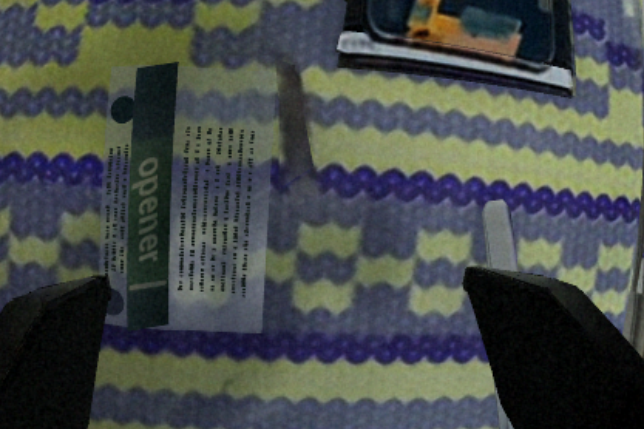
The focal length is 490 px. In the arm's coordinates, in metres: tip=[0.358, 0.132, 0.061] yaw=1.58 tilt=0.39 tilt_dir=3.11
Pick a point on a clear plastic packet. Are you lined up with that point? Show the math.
Clear plastic packet: pixel (190, 150)
Going straight down, the gripper lands at: (275, 251)
Gap right in the image ≈ -0.027 m
Gap up in the image ≈ 0.033 m
Image right, in the arm's axes = (cos(yaw), sin(yaw)) = (cos(1.58), sin(1.58)) = (-0.009, 1.000)
Image up, in the arm's axes = (-sin(yaw), cos(yaw)) = (-1.000, -0.009)
Move = gap right × image right + gap up × image up = -0.027 × (-0.009, 1.000) + 0.033 × (-1.000, -0.009) = (-0.033, -0.027) m
New position = tip + move = (0.358, 0.132) + (-0.033, -0.027) = (0.325, 0.105) m
Distance to move = √((-0.033)² + (-0.027)²) = 0.043 m
Lined up (within 0.02 m)? 0.043 ≥ 0.02, so no
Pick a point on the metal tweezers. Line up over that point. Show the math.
Metal tweezers: pixel (504, 236)
Going straight down, the gripper lands at: (275, 251)
Gap right in the image ≈ 0.081 m
Gap up in the image ≈ 0.003 m
Image right, in the arm's axes = (cos(yaw), sin(yaw)) = (cos(1.58), sin(1.58)) = (-0.009, 1.000)
Image up, in the arm's axes = (-sin(yaw), cos(yaw)) = (-1.000, -0.009)
Move = gap right × image right + gap up × image up = 0.081 × (-0.009, 1.000) + 0.003 × (-1.000, -0.009) = (-0.004, 0.081) m
New position = tip + move = (0.358, 0.132) + (-0.004, 0.081) = (0.354, 0.213) m
Distance to move = √((-0.004)² + 0.081²) = 0.081 m
Lined up before the move (within 0.02 m)? 0.081 ≥ 0.02, so no
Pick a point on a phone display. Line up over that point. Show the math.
Phone display: pixel (558, 81)
Going straight down, the gripper lands at: (275, 251)
Gap right in the image ≈ 0.105 m
Gap up in the image ≈ 0.060 m
Image right, in the arm's axes = (cos(yaw), sin(yaw)) = (cos(1.58), sin(1.58)) = (-0.009, 1.000)
Image up, in the arm's axes = (-sin(yaw), cos(yaw)) = (-1.000, -0.009)
Move = gap right × image right + gap up × image up = 0.105 × (-0.009, 1.000) + 0.060 × (-1.000, -0.009) = (-0.061, 0.104) m
New position = tip + move = (0.358, 0.132) + (-0.061, 0.104) = (0.297, 0.236) m
Distance to move = √((-0.061)² + 0.104²) = 0.121 m
Lined up before the move (within 0.02 m)? 0.121 ≥ 0.02, so no
